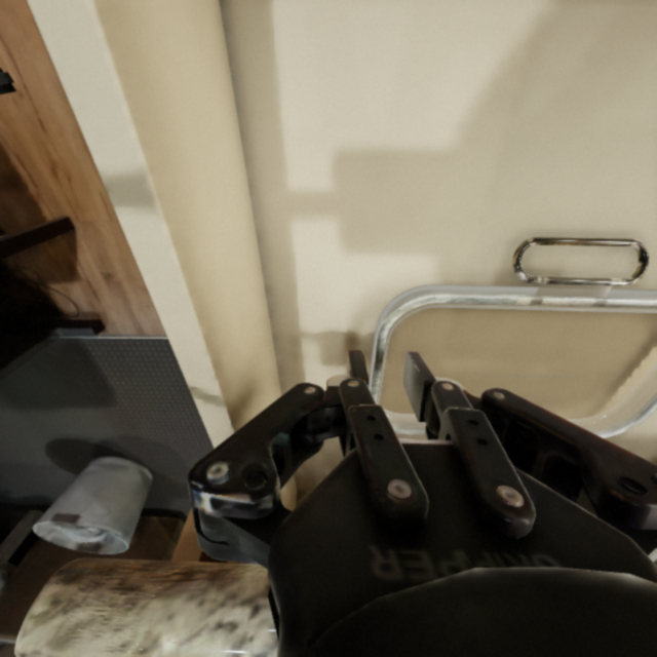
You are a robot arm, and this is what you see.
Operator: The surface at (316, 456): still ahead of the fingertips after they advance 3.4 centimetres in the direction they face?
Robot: yes
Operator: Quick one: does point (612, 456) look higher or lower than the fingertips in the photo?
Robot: Point (612, 456) is lower in the photo.
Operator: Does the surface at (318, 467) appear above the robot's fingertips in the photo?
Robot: No.
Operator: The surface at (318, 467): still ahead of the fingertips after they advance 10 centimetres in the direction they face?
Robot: no
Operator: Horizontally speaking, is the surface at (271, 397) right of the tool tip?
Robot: no
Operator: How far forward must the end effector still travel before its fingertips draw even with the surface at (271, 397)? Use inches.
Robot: The surface at (271, 397): 0.3 inches.
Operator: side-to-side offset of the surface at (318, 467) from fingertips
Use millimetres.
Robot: 41 millimetres to the left to line up with the surface at (318, 467).
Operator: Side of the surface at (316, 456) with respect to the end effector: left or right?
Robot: I'm going with left.
